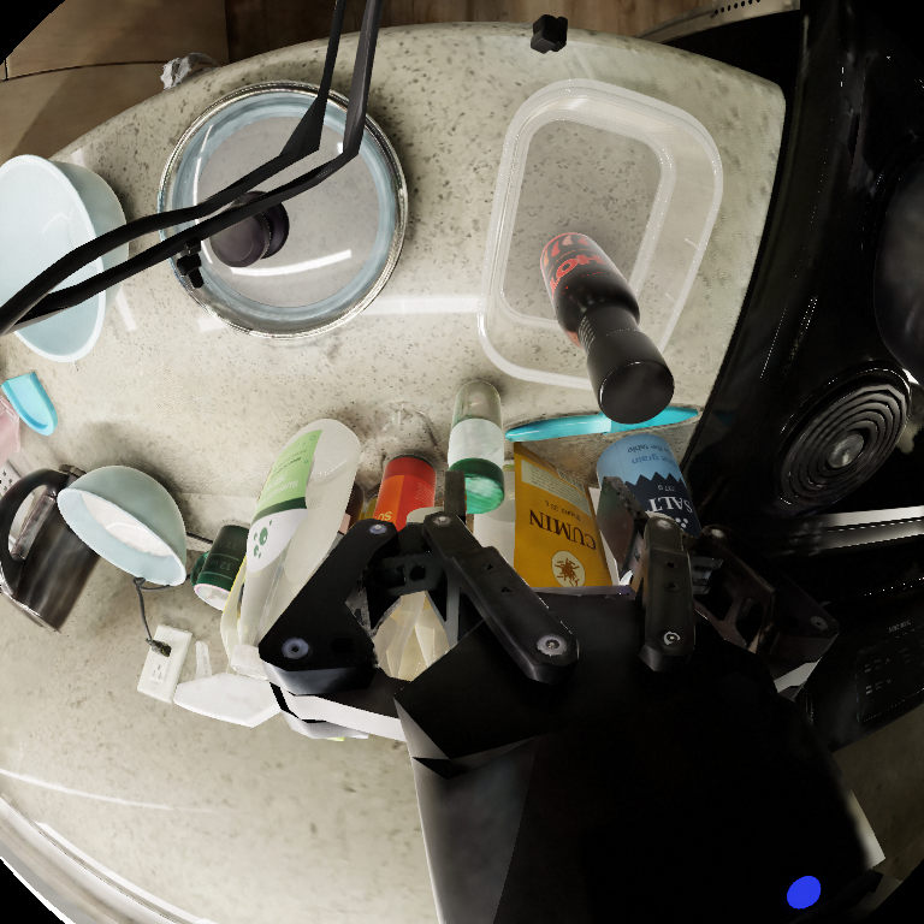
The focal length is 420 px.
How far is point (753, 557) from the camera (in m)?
0.103
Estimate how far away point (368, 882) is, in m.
0.290
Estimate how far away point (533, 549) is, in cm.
32.6
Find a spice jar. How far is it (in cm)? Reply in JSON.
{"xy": [483, 400], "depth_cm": 32.8}
